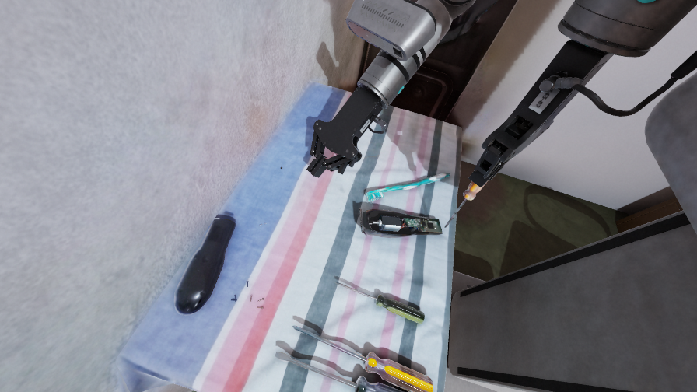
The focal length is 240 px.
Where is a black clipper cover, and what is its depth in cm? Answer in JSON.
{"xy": [201, 274], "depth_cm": 31.8}
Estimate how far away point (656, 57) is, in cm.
85.8
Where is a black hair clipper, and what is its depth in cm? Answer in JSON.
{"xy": [407, 223], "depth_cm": 38.9}
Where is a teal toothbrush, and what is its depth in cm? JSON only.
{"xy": [378, 194], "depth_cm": 42.0}
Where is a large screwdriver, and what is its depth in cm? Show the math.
Pixel: (409, 381)
Edge pixels: (292, 326), (433, 391)
Span in pixels = sqrt((433 - 292)**2 + (391 - 326)**2) = 155 px
Actual span ~ 18.3 cm
Distance = focal length * actual span / span in pixels = 240 * 18.3 / 155 = 28.3 cm
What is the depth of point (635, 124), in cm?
104.4
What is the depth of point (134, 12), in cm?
18.0
